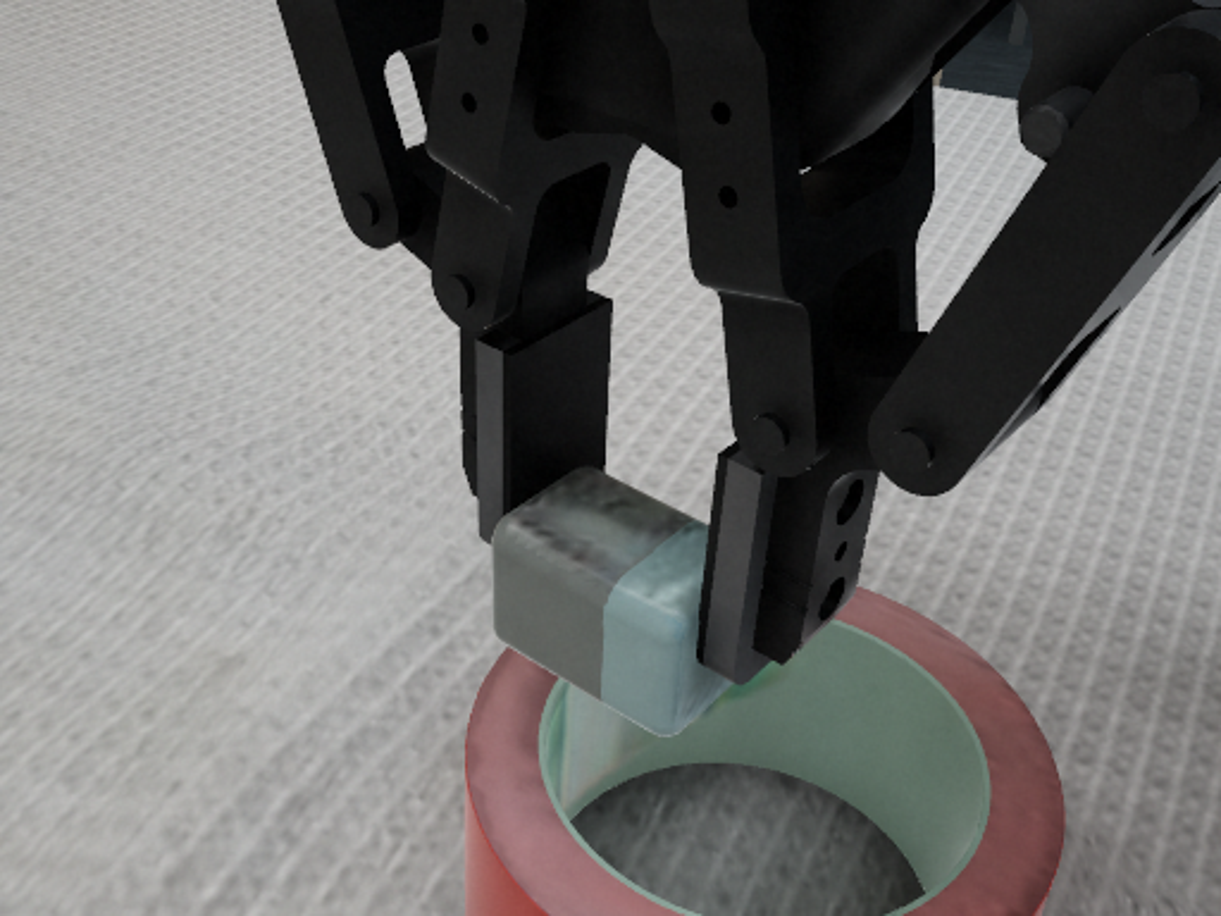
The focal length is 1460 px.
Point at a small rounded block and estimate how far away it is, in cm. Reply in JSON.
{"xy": [640, 690], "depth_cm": 20.1}
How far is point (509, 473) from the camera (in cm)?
20.8
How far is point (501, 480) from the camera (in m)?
0.21
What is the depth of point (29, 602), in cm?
34.6
